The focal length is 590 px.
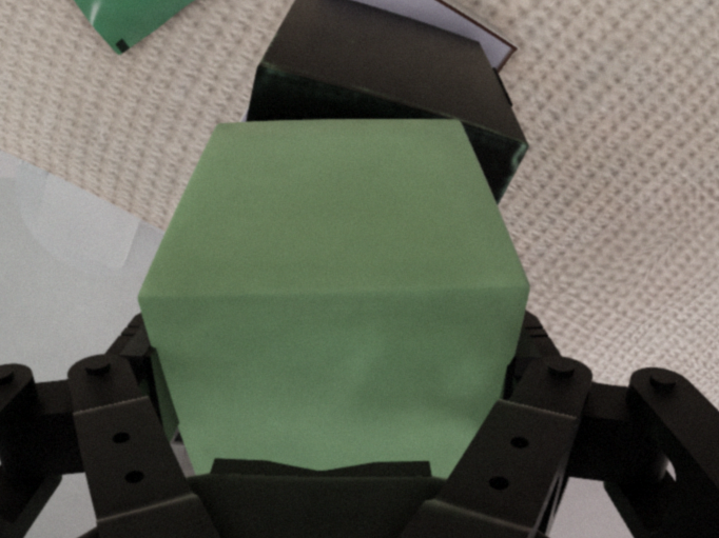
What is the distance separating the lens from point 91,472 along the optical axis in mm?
66

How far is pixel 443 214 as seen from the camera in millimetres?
115

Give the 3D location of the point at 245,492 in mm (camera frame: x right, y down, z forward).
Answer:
(-15, 30, 73)

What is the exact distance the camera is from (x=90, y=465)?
2.65 inches

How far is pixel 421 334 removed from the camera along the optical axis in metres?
0.104

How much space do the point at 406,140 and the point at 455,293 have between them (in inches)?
2.16

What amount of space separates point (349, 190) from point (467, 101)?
0.262 ft

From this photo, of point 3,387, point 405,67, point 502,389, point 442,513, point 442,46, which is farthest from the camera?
point 442,46

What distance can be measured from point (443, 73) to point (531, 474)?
160 millimetres

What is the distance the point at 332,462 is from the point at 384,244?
0.053 m

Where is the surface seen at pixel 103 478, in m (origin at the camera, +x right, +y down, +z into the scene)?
(-0.032, 0.026, 0.065)

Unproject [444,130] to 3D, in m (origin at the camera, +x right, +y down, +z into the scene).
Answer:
(0.021, -0.035, 0.145)

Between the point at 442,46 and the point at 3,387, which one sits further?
the point at 442,46

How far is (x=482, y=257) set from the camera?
0.341ft

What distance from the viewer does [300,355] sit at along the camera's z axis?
4.28 inches

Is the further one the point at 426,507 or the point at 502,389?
the point at 502,389

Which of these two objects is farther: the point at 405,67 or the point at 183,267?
the point at 405,67

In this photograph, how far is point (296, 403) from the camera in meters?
0.117

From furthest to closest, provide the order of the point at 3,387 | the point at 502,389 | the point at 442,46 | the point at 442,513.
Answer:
the point at 442,46, the point at 502,389, the point at 3,387, the point at 442,513

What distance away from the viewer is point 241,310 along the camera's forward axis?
103mm

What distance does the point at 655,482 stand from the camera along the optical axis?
9.6cm

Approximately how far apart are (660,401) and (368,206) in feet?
0.220

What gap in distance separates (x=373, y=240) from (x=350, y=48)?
102 mm
